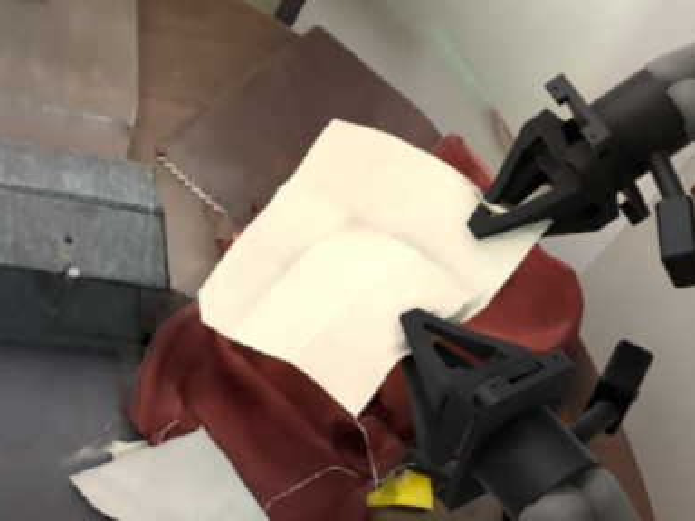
Compare the depth of the spot at pixel column 308, row 518 and the spot at pixel column 87, row 60; which is closer to the camera?
Answer:
the spot at pixel column 308, row 518
Tell which is farther away: the spot at pixel column 505, row 393 or the spot at pixel column 221, row 299.
Answer:
the spot at pixel column 221, row 299
Is the spot at pixel column 57, row 71 further away from the camera than the spot at pixel column 422, row 386? Return a boolean.
Answer:
true
For this image, determine the depth of the spot at pixel column 487, row 210. A rough figure will do.
Answer:
82 cm
